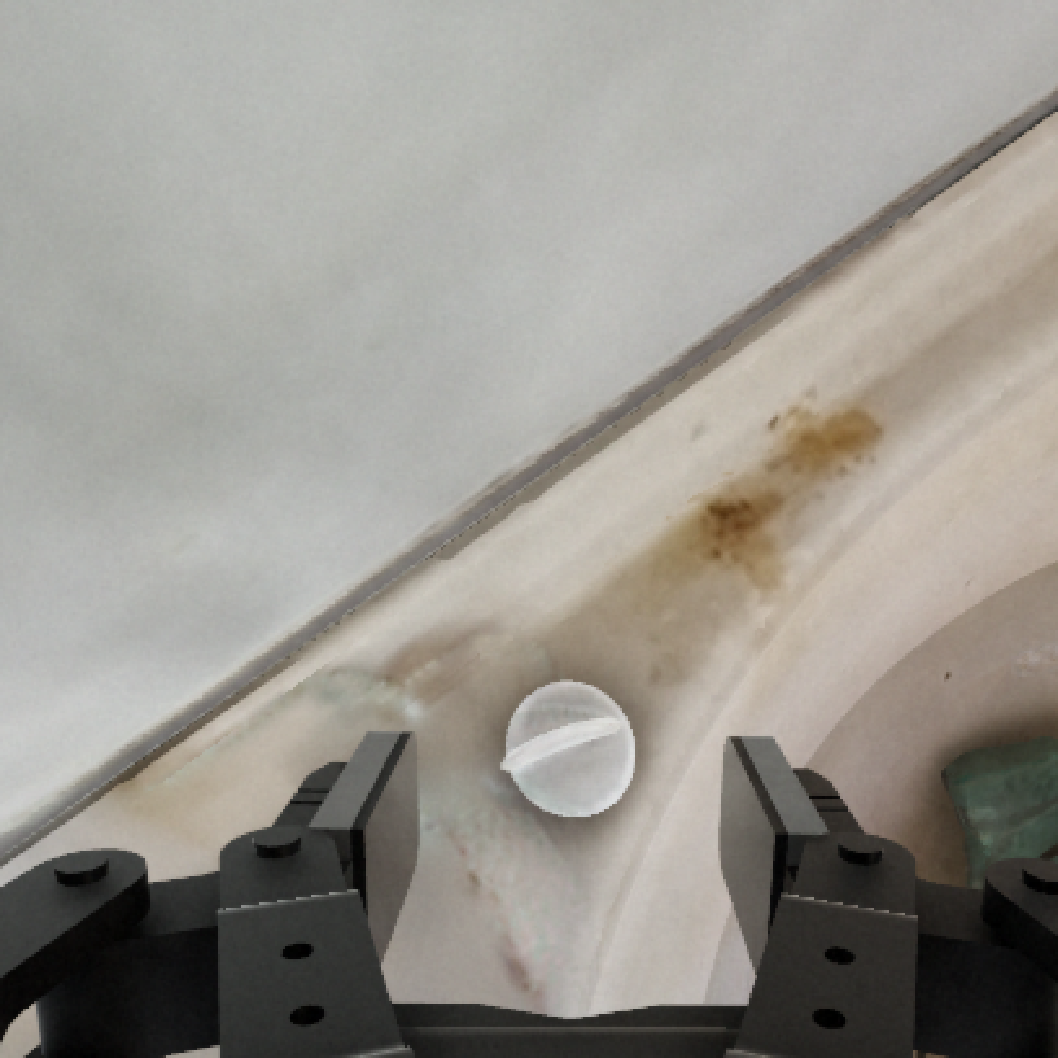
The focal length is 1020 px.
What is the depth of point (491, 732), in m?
0.20
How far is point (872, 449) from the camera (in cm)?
21.5
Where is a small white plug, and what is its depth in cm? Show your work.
Position in the image: (558, 742)
Endpoints: (523, 702), (619, 798)
Size in pixels = sqrt((619 - 523)**2 + (798 - 702)**2) = 136 px
Actual size ~ 2.5 cm
Depth = focal length * actual size / size in pixels = 1020 * 2.5 / 136 = 18.8 cm
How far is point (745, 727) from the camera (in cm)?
26.2
